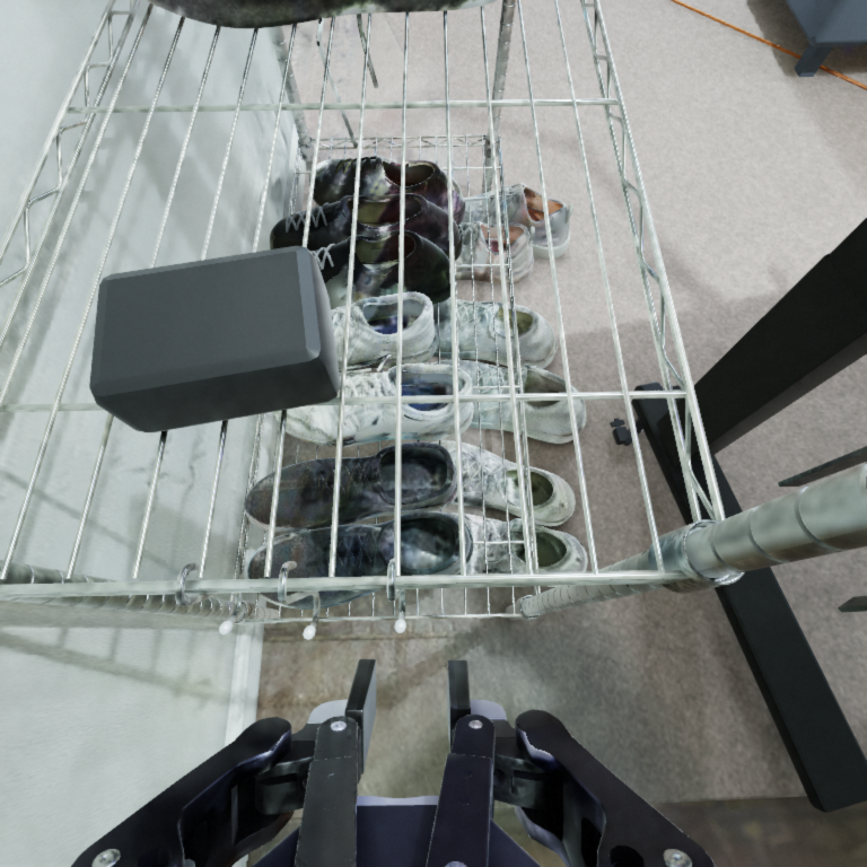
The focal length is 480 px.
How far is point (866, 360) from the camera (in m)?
0.924
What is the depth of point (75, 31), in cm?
40.9
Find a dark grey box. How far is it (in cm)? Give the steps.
Position in the image: (181, 378)
Endpoints: (91, 359), (331, 322)
Apparent size = √((331 - 91)² + (359 - 322)²) = 243 px
Real size ≈ 10.5 cm
Distance from the camera = focal length × real size / apparent size = 480 × 10.5 / 243 = 20.7 cm
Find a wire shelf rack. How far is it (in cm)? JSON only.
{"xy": [820, 526], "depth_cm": 14.3}
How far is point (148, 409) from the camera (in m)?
0.217
